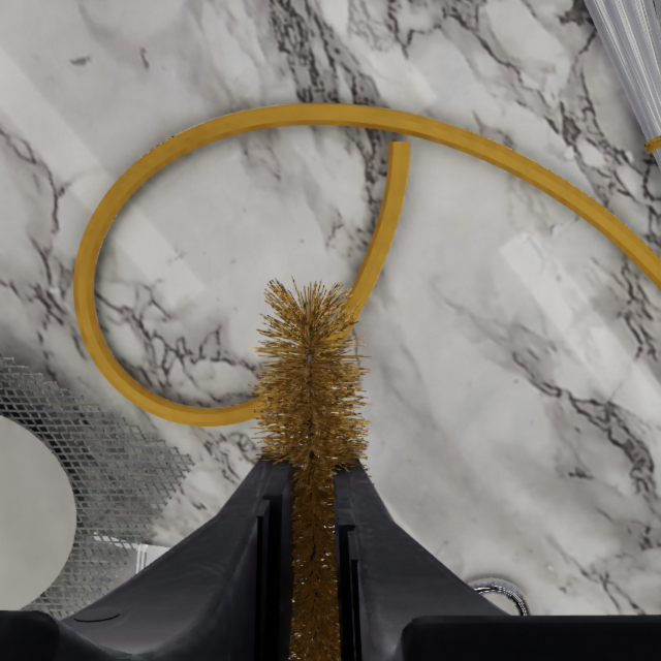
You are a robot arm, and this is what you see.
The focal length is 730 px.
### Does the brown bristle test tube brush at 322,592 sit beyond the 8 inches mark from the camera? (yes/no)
no

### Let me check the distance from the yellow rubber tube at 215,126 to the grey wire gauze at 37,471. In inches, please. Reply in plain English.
The distance of the yellow rubber tube at 215,126 from the grey wire gauze at 37,471 is about 5.1 inches.

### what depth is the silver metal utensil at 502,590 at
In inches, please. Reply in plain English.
The silver metal utensil at 502,590 has a depth from the camera of 10.0 inches.

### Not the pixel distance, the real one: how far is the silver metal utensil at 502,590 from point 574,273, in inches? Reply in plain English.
The silver metal utensil at 502,590 and point 574,273 sit about 4.4 inches from each other.

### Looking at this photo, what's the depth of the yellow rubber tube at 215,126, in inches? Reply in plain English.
The distance between the lens and the yellow rubber tube at 215,126 is 8.6 inches.

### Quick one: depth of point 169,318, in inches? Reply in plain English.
The range from the camera to point 169,318 is 9.5 inches.

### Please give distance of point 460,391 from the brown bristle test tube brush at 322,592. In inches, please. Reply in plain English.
The real-world distance between point 460,391 and the brown bristle test tube brush at 322,592 is approximately 4.5 inches.

